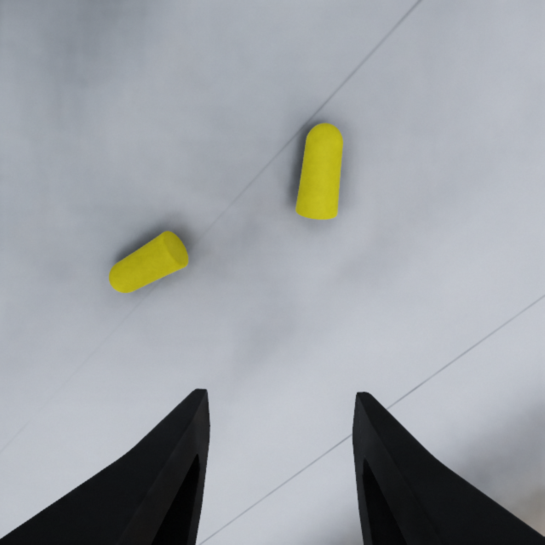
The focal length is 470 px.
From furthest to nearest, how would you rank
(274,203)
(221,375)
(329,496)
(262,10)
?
(329,496)
(221,375)
(274,203)
(262,10)

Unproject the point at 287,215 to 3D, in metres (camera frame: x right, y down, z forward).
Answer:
(0.004, -0.016, 0.137)

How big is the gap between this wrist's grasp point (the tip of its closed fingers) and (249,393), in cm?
5.6

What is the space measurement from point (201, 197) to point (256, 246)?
22 millimetres

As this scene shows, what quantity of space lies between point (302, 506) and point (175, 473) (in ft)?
0.434

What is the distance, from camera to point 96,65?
119 millimetres

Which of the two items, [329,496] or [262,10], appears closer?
[262,10]

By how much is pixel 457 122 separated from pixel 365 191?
29mm

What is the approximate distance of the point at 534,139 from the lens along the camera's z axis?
0.416 ft

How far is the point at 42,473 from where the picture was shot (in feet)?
0.614

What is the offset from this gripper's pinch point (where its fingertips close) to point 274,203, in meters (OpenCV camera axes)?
(-0.002, -0.053, 0.021)

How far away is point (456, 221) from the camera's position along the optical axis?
0.452 ft

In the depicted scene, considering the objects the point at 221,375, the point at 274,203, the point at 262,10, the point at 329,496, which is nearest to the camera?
the point at 262,10

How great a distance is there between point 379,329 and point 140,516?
10.6 centimetres

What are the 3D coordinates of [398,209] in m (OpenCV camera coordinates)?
(0.036, -0.018, 0.136)

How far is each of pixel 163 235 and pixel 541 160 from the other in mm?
106

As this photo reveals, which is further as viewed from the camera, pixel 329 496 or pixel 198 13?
pixel 329 496

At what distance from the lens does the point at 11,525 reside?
0.664 ft

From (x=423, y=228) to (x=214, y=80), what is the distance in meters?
0.072

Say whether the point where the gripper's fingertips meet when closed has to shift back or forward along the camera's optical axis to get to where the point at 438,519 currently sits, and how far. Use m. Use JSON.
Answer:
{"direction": "back", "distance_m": 0.053}

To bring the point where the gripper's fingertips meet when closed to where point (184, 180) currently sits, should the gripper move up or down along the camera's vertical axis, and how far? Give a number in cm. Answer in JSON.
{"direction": "up", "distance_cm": 5.9}

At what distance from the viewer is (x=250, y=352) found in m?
0.160

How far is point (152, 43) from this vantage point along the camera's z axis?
0.383 ft

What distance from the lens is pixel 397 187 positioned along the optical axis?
13.3 centimetres

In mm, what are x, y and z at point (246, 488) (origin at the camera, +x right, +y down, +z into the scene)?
(-10, 87, 191)

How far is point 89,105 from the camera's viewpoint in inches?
4.86

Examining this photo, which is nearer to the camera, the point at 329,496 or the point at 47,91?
the point at 47,91
